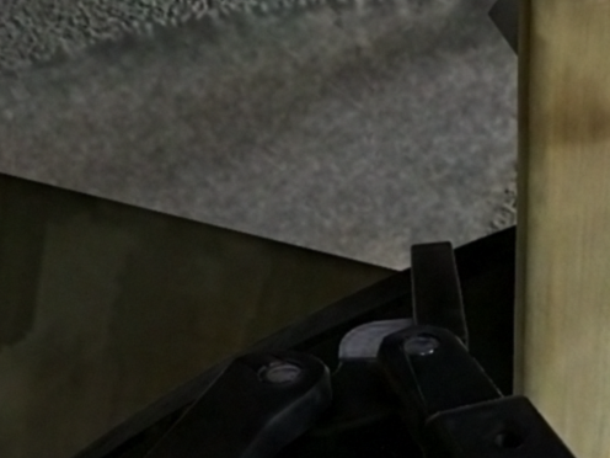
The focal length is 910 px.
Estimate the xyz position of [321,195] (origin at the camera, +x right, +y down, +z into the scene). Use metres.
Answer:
(0.019, -0.036, 0.993)

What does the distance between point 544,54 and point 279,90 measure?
2.637 feet

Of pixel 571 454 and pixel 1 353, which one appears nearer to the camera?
pixel 571 454

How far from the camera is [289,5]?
0.93 metres

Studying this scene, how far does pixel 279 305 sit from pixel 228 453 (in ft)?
3.11

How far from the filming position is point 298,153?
98.0cm

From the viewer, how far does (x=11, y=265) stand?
1061 millimetres

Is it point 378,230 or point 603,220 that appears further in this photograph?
point 378,230

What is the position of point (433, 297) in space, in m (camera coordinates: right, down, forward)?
(0.020, 0.011, 0.142)

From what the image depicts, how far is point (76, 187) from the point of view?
101.4 centimetres

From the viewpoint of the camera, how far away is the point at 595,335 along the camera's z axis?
0.19 meters

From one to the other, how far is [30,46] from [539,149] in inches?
34.33

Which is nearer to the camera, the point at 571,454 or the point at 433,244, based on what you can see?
the point at 571,454

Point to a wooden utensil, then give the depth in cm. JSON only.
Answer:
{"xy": [568, 234], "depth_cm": 18.3}

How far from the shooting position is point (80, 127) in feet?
3.25

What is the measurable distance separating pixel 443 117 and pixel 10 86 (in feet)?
1.46

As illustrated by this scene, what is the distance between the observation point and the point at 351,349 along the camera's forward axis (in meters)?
0.14

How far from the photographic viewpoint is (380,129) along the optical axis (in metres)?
0.96
